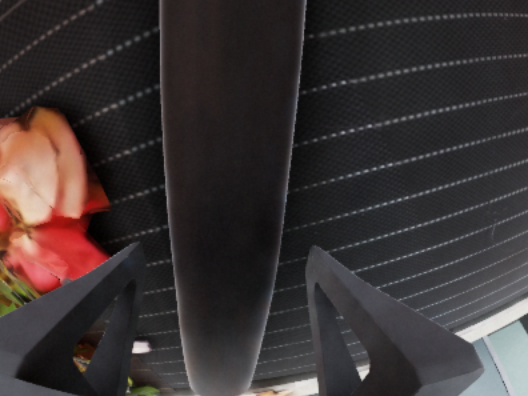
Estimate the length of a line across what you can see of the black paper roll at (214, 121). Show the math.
Real size ≈ 4.1 cm
Endpoints: (161, 120), (294, 123)
Size in pixels = √((294 − 161)² + (123 − 120)²) = 133 px
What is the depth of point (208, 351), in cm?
14.6
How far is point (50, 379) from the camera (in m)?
0.051
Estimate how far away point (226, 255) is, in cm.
11.1
